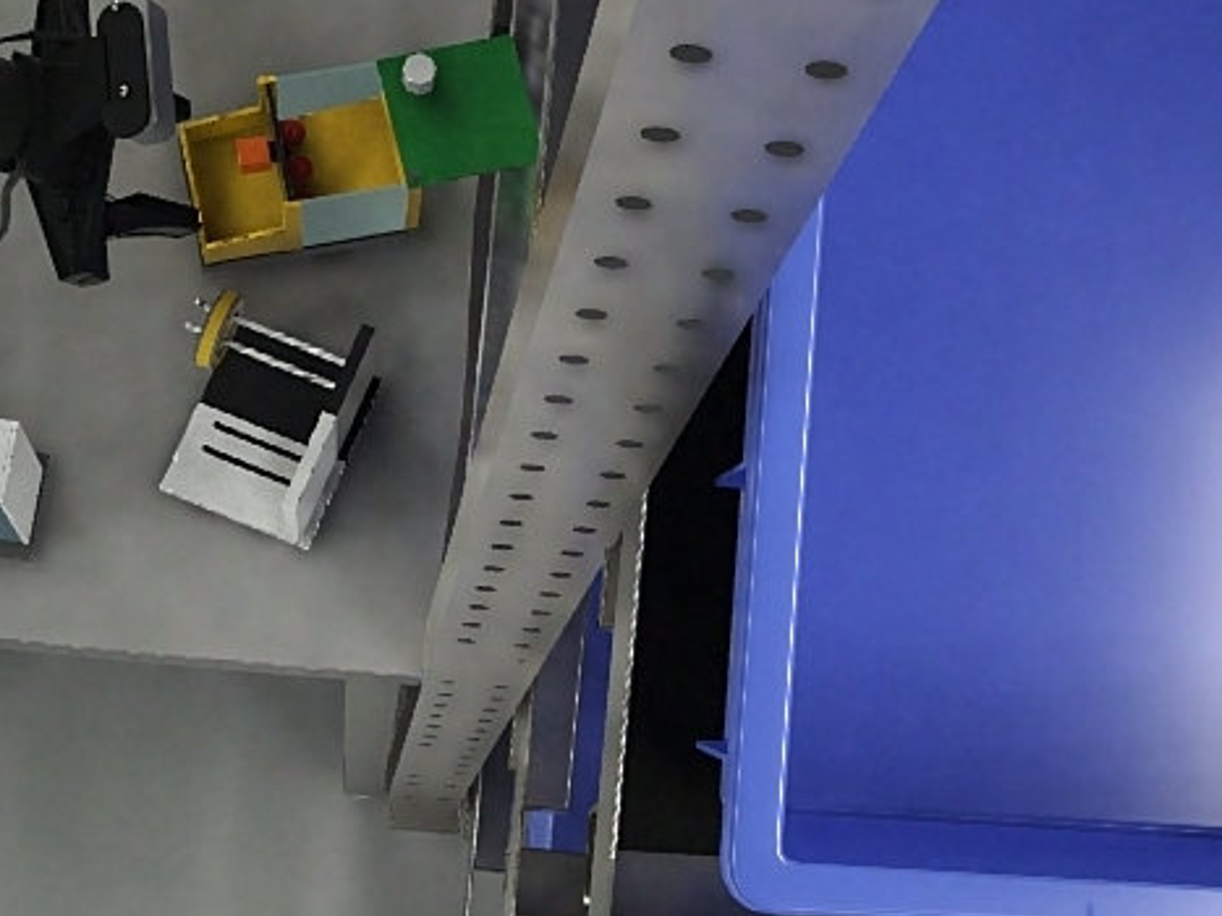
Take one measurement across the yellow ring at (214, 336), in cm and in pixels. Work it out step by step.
Real size: about 4.6 cm
Edge pixels: (200, 365), (236, 293)
Size in pixels = sqrt((236 - 200)^2 + (365 - 293)^2) = 80 px
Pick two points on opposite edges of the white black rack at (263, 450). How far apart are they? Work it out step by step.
Real size: about 11.5 cm
Edge pixels: (234, 520), (309, 345)
Size in pixels = sqrt((309 - 234)^2 + (520 - 345)^2) = 190 px
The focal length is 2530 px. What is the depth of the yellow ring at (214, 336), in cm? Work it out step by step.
Distance from the camera = focal length * real size / size in pixels = 2530 * 4.6 / 80 = 145.5 cm
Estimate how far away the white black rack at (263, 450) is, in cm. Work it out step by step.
Distance from the camera = focal length * real size / size in pixels = 2530 * 11.5 / 190 = 153.1 cm
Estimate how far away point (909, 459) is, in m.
1.002
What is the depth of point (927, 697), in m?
0.993
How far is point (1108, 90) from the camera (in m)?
1.029
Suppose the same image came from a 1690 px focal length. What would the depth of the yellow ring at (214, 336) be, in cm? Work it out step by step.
Distance from the camera = focal length * real size / size in pixels = 1690 * 4.6 / 80 = 97.2 cm
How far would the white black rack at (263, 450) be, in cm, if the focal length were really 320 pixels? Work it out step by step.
Distance from the camera = focal length * real size / size in pixels = 320 * 11.5 / 190 = 19.4 cm
